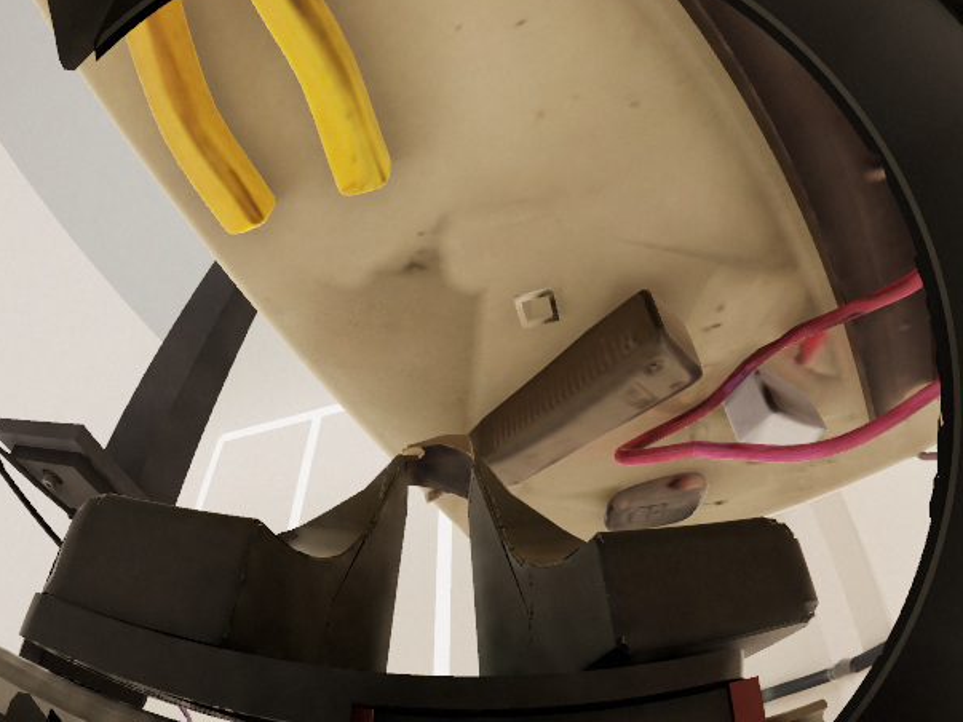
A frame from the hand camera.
Centering the tool tip on the red cable @ (x=863, y=307) calls for a sideways translation of 15 centimetres to the right.
Measured along the approach axis, the fingertips are short of the red cable @ (x=863, y=307) by 2 centimetres.
With respect to the fingers, the yellow handled cutting pliers @ (x=307, y=32) is located on the left.
Only counting the approach direction, the yellow handled cutting pliers @ (x=307, y=32) is forward of the fingertip plane by 3 centimetres.
